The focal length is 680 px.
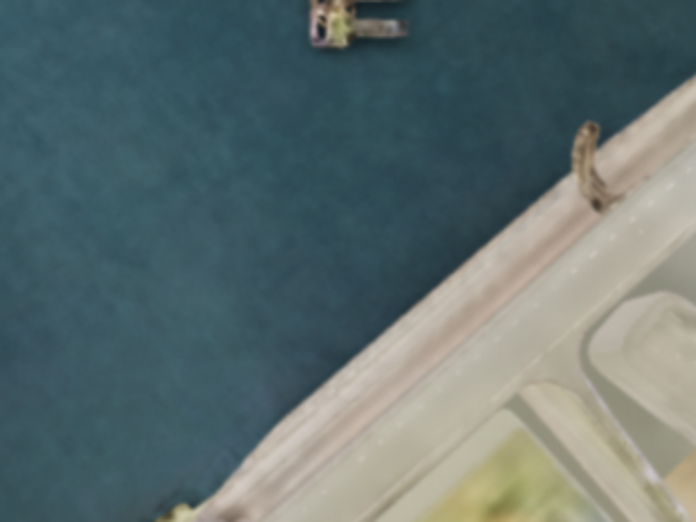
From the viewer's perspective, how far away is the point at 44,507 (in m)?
0.32

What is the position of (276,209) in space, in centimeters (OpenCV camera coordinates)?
(-2.5, -2.0, 31.9)

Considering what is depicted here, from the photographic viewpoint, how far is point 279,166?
32.1 centimetres

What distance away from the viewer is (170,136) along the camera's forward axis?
12.85 inches

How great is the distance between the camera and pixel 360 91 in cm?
32.1

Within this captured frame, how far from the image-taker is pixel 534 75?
31.4 cm

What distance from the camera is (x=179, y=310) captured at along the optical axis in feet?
1.04

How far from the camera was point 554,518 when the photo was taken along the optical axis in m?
0.10

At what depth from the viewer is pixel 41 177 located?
330 mm

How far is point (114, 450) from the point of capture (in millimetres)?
315
